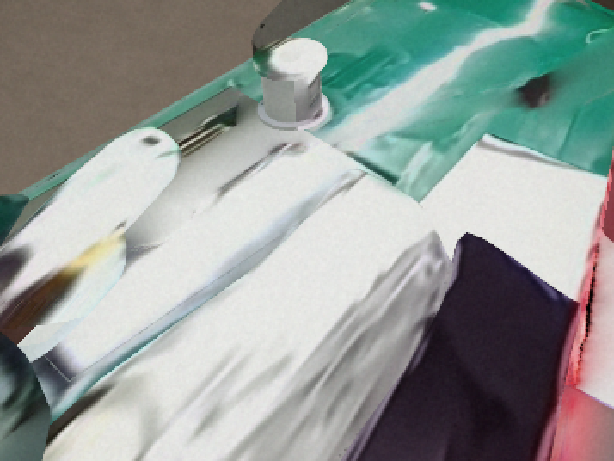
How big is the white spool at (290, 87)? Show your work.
Actual size ≈ 9.5 cm
Edge pixels: (288, 37), (293, 130)
Size in pixels = √((293 − 288)² + (130 − 37)²) = 93 px
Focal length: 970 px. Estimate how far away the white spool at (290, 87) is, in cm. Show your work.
Depth = focal length × actual size / size in pixels = 970 × 9.5 / 93 = 99.1 cm
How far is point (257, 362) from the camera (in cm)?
74.5
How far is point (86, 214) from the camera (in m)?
0.857
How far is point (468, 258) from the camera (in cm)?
79.8
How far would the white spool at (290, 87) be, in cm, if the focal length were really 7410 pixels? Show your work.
Depth = focal length × actual size / size in pixels = 7410 × 9.5 / 93 = 756.9 cm
